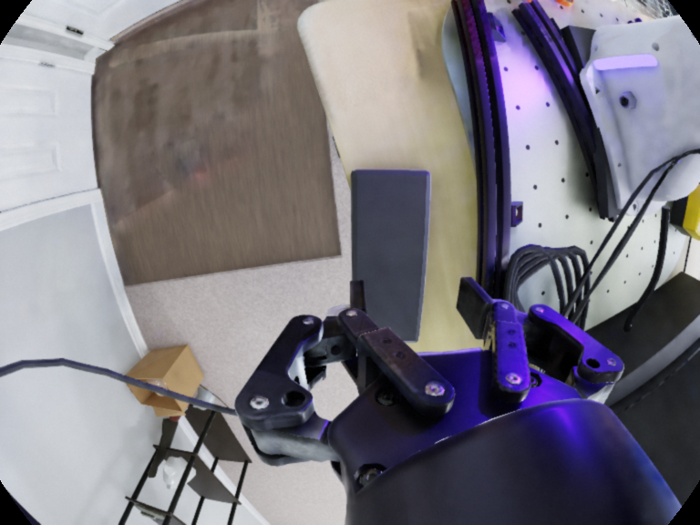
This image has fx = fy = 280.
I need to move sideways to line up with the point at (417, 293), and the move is 21 mm right.
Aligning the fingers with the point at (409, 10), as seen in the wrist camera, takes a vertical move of 238 mm up.
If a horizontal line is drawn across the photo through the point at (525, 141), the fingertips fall below it.
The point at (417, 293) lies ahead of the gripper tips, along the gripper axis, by 65 mm.
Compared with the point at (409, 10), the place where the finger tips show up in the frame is lower.
